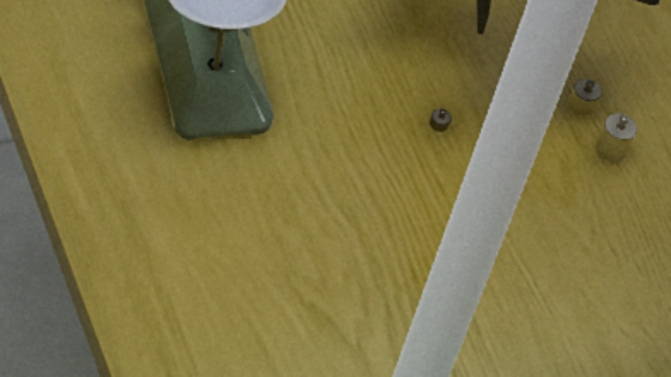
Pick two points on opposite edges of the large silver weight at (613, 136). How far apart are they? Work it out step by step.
Physical size ≈ 2.3 cm
Edge pixels: (601, 131), (631, 144)
Size in the image = √((631 − 601)² + (144 − 131)²) = 33 px
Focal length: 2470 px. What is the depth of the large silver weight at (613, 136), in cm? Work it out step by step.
Depth = focal length × physical size ÷ size in the image = 2470 × 2.3 ÷ 33 = 172.2 cm
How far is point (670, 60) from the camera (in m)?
1.816
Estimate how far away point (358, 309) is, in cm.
163.3
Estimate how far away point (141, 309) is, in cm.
160.7
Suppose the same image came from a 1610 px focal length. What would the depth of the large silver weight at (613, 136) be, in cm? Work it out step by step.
Depth = focal length × physical size ÷ size in the image = 1610 × 2.3 ÷ 33 = 112.2 cm
